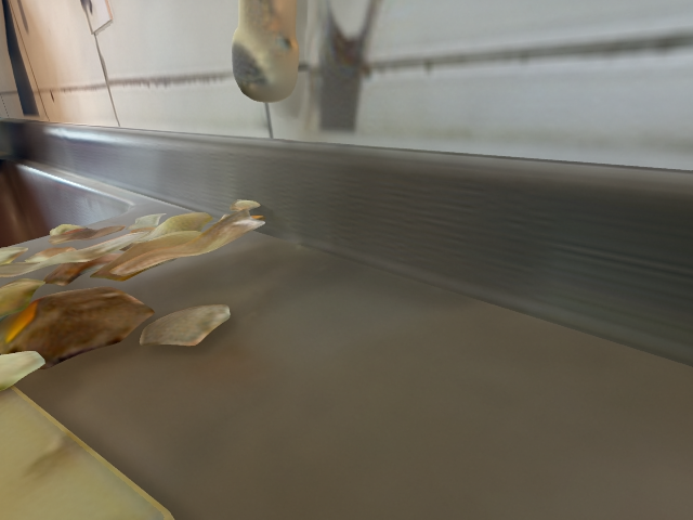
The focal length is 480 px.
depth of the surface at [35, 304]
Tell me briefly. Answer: The surface at [35, 304] sits 224mm from the camera.
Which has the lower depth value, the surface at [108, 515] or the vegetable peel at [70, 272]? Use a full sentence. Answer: Looking at the surface at [108, 515] and the vegetable peel at [70, 272], what sits nearer the lens is the surface at [108, 515].
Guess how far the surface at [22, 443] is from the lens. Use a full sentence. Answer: The camera sees the surface at [22, 443] at a depth of 149mm.
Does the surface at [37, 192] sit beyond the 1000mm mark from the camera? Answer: No
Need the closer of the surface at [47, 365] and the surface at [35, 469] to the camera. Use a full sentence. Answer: Of the surface at [47, 365] and the surface at [35, 469], the shallower in depth is the surface at [35, 469].
